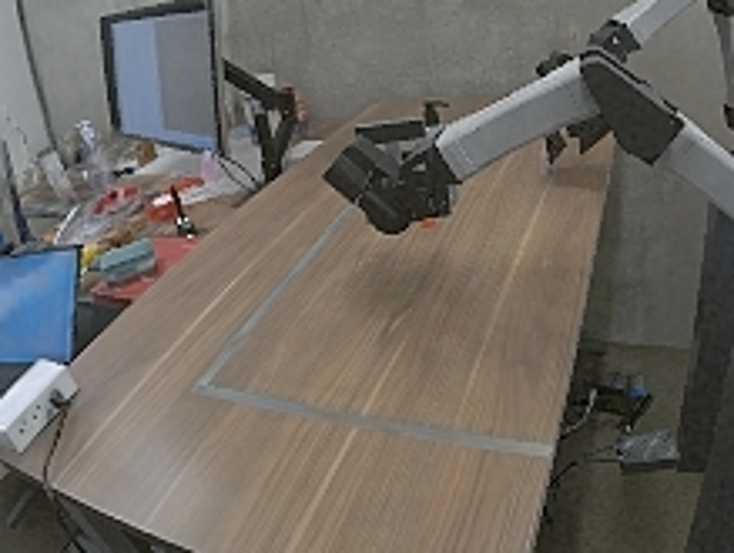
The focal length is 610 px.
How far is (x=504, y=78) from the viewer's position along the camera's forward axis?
1.653 meters

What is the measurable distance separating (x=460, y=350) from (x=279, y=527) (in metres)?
0.318

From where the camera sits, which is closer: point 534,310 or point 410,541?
point 410,541

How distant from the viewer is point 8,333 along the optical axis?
1045 millimetres

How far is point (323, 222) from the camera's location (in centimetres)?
114.2

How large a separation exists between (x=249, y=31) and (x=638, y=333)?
167.5 cm

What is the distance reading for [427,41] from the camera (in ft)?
5.560

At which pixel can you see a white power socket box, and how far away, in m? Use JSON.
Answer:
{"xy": [28, 393], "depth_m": 0.764}

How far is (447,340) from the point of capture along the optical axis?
77.5cm

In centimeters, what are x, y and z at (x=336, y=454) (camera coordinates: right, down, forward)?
(-3.8, 19.1, 64.5)

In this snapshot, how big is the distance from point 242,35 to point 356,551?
182.0cm

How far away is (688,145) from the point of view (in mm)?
565

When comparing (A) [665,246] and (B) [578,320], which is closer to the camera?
(B) [578,320]

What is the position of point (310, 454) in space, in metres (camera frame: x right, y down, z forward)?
(-0.068, 0.193, 0.652)

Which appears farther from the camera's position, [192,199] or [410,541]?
[192,199]

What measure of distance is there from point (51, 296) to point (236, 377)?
471 mm

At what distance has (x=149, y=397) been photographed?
0.791 meters

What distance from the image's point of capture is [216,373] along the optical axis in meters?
0.808
